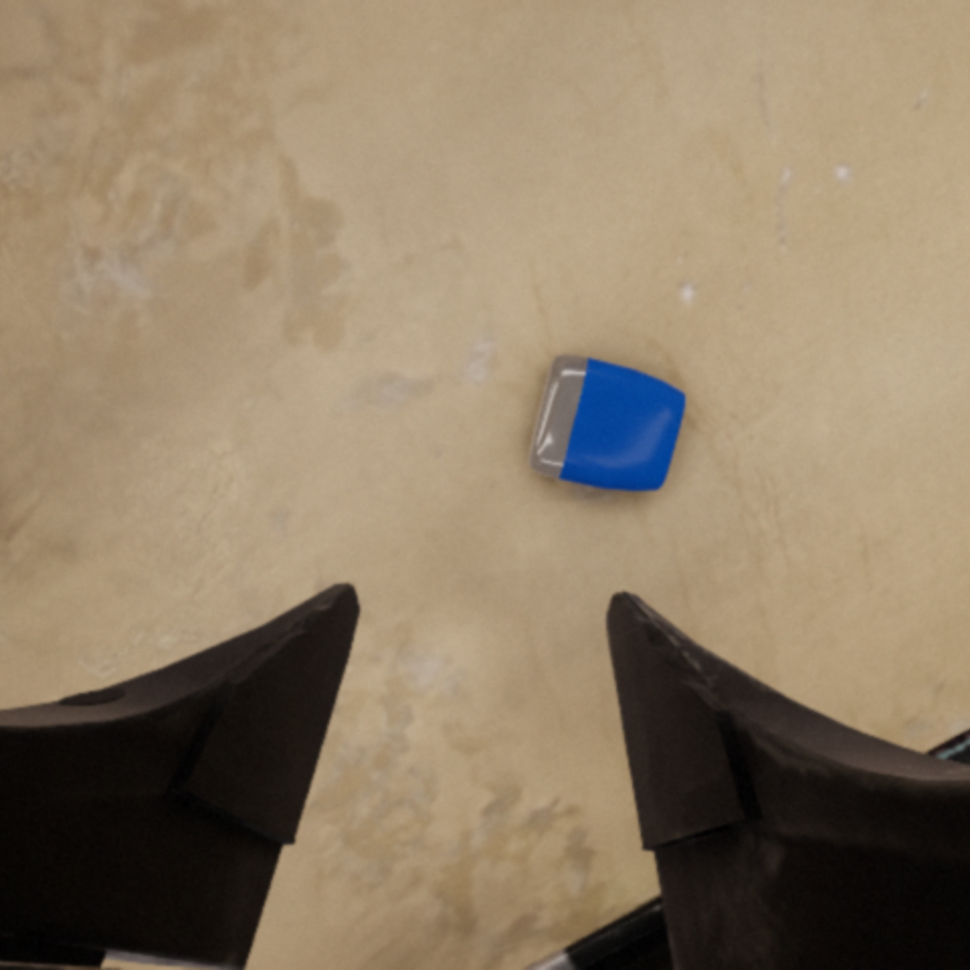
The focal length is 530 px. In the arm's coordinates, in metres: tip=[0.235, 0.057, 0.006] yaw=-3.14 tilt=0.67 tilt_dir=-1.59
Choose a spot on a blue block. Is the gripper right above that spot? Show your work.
Blue block: at (617, 449)
Going straight down, the gripper lands at: (489, 516)
Gap right in the image ≈ 0.047 m
Gap up in the image ≈ 0.032 m
Image right, in the arm's axes = (cos(yaw), sin(yaw)) = (cos(-3.14), sin(-3.14)) = (-1.000, -0.002)
Image up, in the arm's axes = (-sin(yaw), cos(yaw)) = (0.002, -1.000)
Move = gap right × image right + gap up × image up = 0.047 × (-1.000, -0.002) + 0.032 × (0.002, -1.000) = (-0.047, -0.032) m
Goal = tip + move = (0.235, 0.057) + (-0.047, -0.032) = (0.188, 0.025) m
Distance to move = √((-0.047)² + (-0.032)²) = 0.057 m
Lined up (within 0.02 m)? 0.057 ≥ 0.02, so no
